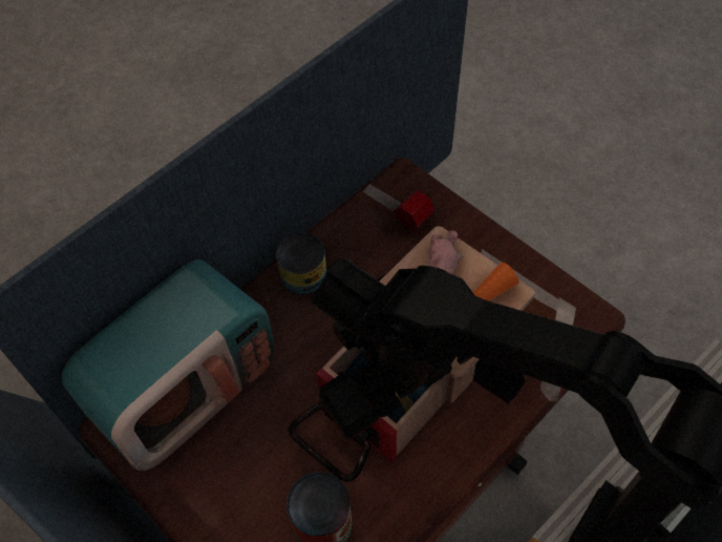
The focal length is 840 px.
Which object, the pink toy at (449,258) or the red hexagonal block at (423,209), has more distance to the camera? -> The red hexagonal block
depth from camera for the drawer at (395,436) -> 0.94 m
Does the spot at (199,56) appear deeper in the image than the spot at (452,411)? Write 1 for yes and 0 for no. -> 1
